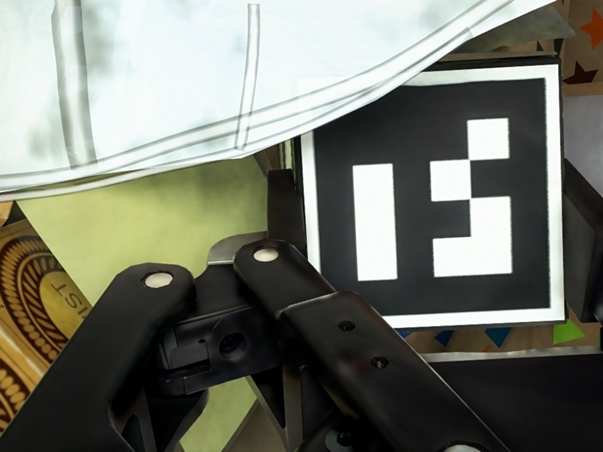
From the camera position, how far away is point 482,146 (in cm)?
14.7

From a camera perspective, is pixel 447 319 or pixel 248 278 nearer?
pixel 248 278

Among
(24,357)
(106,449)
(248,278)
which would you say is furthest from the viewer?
(24,357)

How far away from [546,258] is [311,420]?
0.229ft

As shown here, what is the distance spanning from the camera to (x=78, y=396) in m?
0.09

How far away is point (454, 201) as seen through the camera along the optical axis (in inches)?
5.85

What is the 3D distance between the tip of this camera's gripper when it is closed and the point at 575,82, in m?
0.10

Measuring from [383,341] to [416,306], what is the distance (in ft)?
0.19

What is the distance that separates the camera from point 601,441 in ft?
0.28

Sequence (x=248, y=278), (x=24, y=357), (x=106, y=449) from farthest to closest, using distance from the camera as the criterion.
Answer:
(x=24, y=357) > (x=248, y=278) > (x=106, y=449)

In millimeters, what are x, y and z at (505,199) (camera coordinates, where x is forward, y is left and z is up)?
(148, -43, 6)

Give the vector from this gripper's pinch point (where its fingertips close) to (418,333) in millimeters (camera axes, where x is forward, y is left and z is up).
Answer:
(50, -10, -42)

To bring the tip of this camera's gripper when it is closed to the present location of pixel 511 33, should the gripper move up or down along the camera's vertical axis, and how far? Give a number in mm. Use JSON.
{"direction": "up", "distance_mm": 37}

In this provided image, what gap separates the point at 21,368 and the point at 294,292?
65mm

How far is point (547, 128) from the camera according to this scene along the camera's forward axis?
0.482 ft

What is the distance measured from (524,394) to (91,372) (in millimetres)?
59

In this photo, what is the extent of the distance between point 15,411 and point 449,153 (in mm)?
104

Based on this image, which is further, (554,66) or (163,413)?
(554,66)

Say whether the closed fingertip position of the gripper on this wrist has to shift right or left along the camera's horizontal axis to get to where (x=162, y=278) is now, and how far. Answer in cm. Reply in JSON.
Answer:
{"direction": "left", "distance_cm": 5.0}

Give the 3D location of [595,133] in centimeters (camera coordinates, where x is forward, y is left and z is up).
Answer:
(17.9, -7.5, 2.4)

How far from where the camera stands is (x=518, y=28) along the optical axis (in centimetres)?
16.1

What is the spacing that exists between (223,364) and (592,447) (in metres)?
0.06

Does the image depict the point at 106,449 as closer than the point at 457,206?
Yes

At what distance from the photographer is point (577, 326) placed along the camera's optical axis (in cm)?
19.8

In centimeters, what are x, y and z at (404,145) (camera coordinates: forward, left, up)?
(14.8, -2.2, 1.7)

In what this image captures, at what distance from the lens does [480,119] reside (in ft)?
0.48

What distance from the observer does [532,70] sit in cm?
14.6
